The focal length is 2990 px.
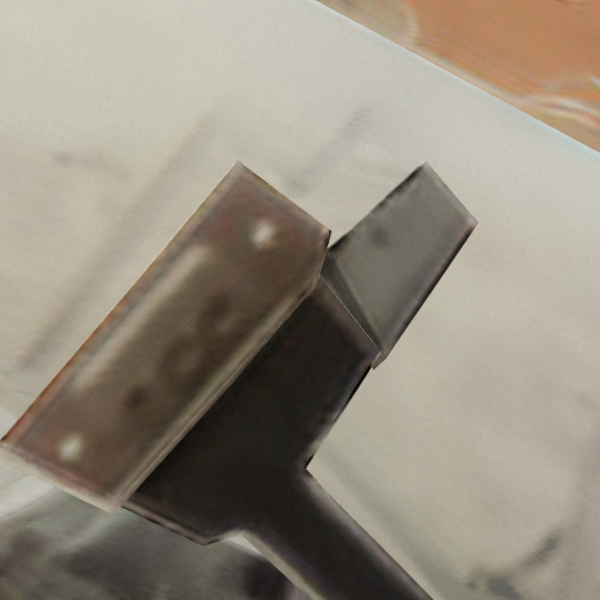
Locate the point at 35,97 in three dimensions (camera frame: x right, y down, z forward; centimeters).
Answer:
(-6.4, -4.9, 72.6)

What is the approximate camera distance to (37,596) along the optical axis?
49.0 centimetres

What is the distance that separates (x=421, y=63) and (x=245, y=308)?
1.237 feet

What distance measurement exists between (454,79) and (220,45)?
78 mm

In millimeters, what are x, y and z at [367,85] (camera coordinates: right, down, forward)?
(18, -59, 820)

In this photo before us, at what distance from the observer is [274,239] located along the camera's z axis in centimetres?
49.5

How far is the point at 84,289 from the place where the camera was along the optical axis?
63.0 centimetres

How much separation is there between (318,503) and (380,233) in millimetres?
57

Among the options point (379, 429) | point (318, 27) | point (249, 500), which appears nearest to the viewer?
point (249, 500)

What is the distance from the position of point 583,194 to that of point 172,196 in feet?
0.474

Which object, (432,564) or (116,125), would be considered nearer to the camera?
(432,564)

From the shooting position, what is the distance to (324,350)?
1.605ft

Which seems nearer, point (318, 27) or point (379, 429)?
point (379, 429)

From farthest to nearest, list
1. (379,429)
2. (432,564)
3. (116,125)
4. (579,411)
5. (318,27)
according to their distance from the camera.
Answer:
1. (318,27)
2. (116,125)
3. (579,411)
4. (379,429)
5. (432,564)

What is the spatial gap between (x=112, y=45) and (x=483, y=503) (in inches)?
8.91

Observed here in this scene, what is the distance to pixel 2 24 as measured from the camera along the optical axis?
0.767 meters

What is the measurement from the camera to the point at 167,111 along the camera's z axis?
2.452ft

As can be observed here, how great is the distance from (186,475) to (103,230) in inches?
7.70

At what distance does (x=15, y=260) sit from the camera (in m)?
0.633

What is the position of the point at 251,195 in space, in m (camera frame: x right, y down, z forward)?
(-0.008, -0.017, 0.500)

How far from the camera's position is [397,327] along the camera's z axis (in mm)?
501

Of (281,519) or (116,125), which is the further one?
(116,125)

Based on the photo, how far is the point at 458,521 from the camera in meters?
0.588
